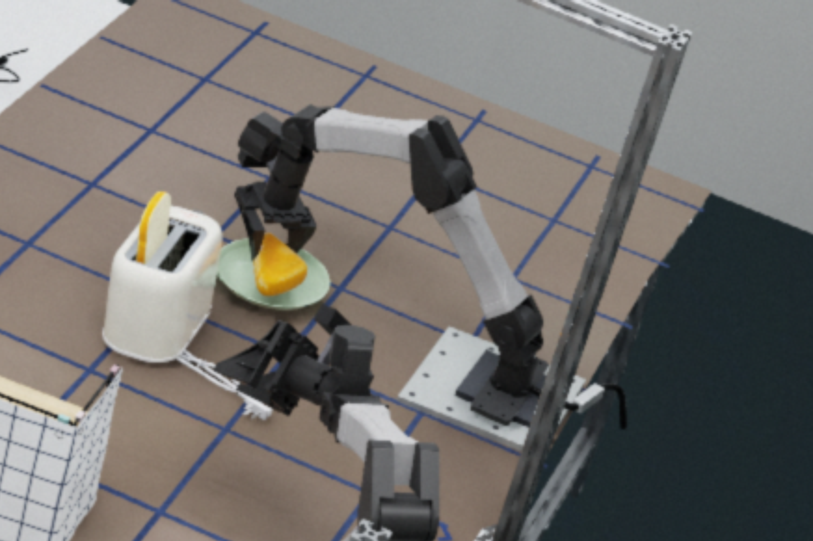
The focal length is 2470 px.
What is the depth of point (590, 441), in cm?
496.9
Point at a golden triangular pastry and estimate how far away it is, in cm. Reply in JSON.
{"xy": [274, 264], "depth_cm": 407.6}
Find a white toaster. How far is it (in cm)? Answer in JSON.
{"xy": [172, 290], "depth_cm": 379.9}
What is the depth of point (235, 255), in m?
4.164
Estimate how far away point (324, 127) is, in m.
3.943
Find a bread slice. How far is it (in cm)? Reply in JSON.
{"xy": [157, 209], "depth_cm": 381.6}
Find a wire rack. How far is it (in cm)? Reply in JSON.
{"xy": [26, 443], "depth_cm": 335.5}
